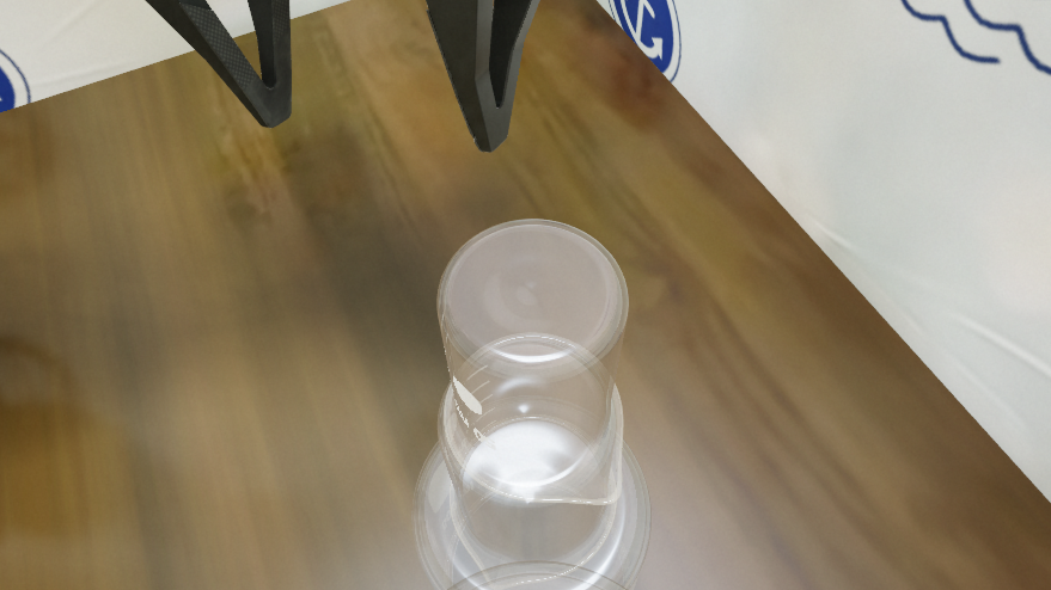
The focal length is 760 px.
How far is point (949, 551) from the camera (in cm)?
36.7
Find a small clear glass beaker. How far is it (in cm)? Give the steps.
Location: (514, 345)
Edge pixels: (446, 357), (618, 363)
Apparent size = √((618 − 446)² + (363 − 357)²) = 172 px
Physical size ≈ 3.7 cm
Depth = focal length × physical size ÷ apparent size = 760 × 3.7 ÷ 172 = 16.3 cm
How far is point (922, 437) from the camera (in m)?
0.401
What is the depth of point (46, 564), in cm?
38.7
